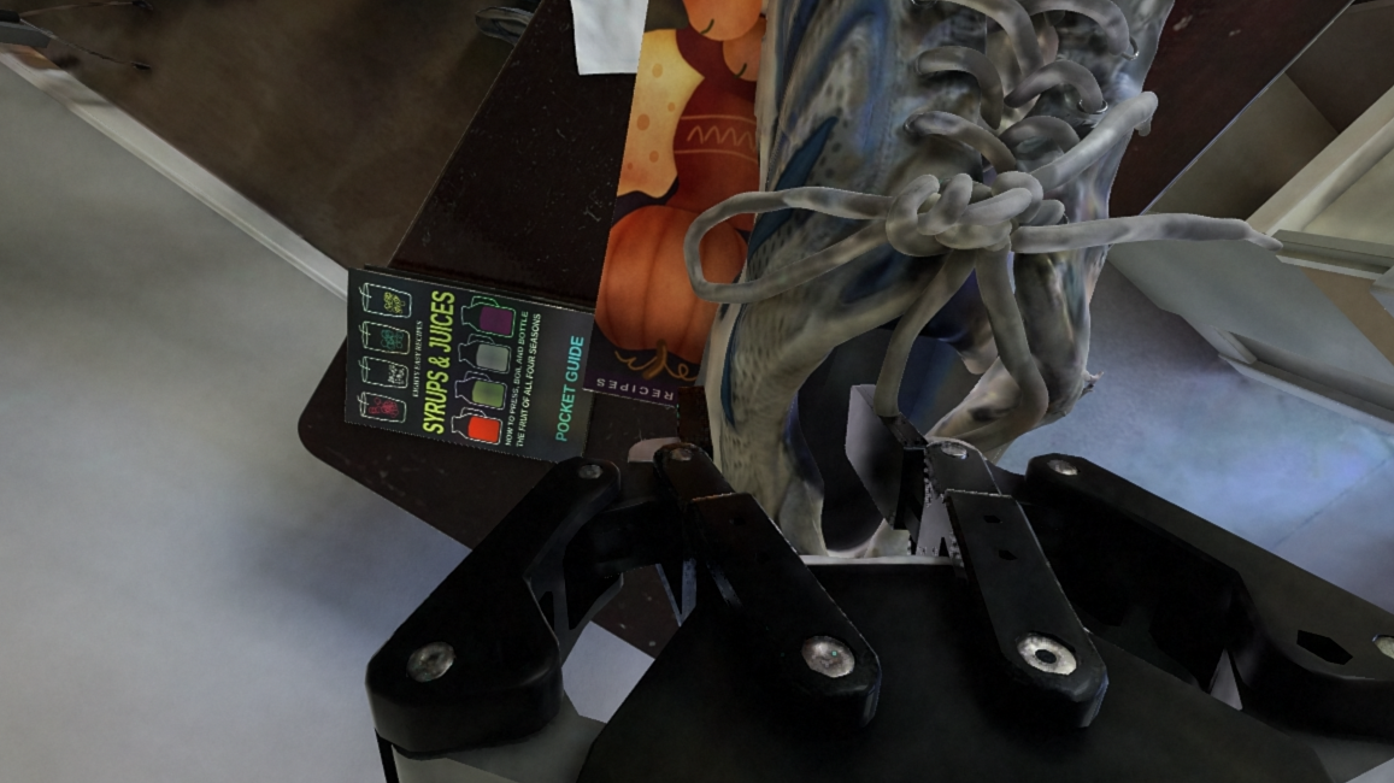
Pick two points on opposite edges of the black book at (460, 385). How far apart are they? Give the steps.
Physical size ≈ 14.6 cm
Edges: (450, 441), (481, 285)
Apparent size = √((481 - 450)² + (441 - 285)²) = 159 px
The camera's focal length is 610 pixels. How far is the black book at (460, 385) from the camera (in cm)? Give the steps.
Distance from the camera = focal length · physical size / apparent size = 610 · 14.6 / 159 = 56.0 cm
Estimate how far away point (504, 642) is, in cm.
7.9
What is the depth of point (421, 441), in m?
0.58
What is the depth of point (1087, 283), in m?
0.15
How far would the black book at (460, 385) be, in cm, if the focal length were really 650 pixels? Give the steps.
Distance from the camera = focal length · physical size / apparent size = 650 · 14.6 / 159 = 59.7 cm
